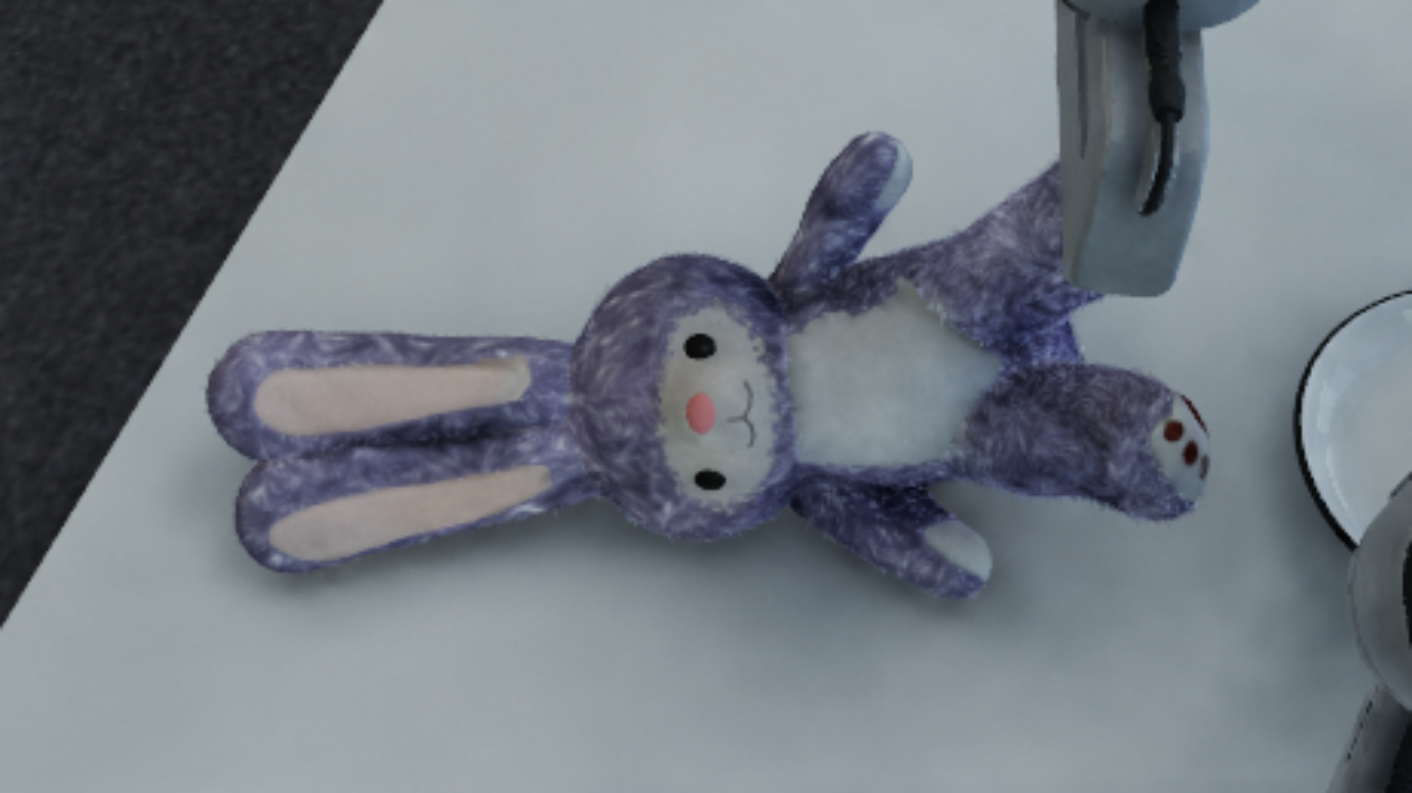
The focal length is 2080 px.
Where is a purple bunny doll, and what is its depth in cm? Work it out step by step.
Position in the image: (650, 427)
Opposite edges: (284, 572), (1084, 311)
Apparent size = √((1084 - 284)² + (572 - 311)²) = 841 px
Actual size ≈ 35.5 cm
Depth = focal length × actual size / apparent size = 2080 × 35.5 / 841 = 87.8 cm
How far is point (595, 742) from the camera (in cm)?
85.5
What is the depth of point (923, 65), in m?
1.101
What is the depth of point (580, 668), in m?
0.876
